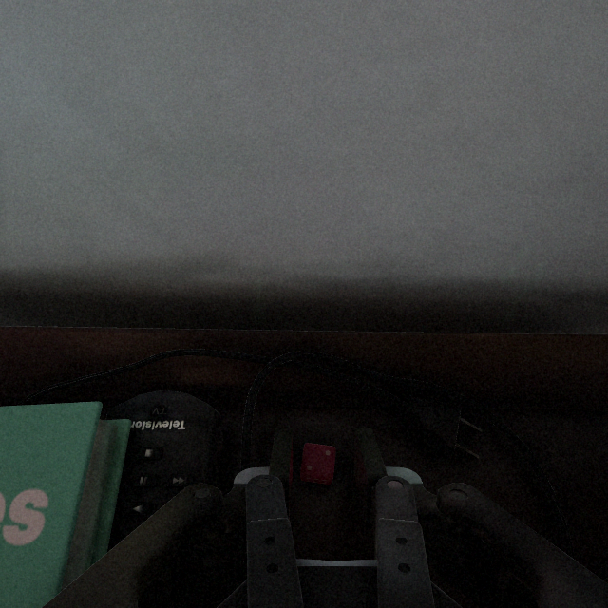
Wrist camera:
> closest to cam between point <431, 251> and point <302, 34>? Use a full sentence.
Between point <431, 251> and point <302, 34>, the one closer to the camera is point <302, 34>.
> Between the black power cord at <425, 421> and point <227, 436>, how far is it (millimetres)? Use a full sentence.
Point <227, 436> and the black power cord at <425, 421> are 90 millimetres apart.
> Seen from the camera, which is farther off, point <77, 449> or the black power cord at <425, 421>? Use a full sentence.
Comparing how far point <77, 449> and the black power cord at <425, 421> are from the camera, the farther is the black power cord at <425, 421>.
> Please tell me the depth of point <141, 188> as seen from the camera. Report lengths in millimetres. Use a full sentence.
Point <141, 188> sits 184 millimetres from the camera.
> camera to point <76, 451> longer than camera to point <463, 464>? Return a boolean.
false
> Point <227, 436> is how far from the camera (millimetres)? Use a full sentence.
The distance between the lens and point <227, 436> is 209 millimetres.
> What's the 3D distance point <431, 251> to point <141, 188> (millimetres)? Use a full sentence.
The distance separating point <431, 251> and point <141, 188> is roughly 135 millimetres.
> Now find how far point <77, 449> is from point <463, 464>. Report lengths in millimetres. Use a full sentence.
The distance separating point <463, 464> and point <77, 449> is roughly 161 millimetres.
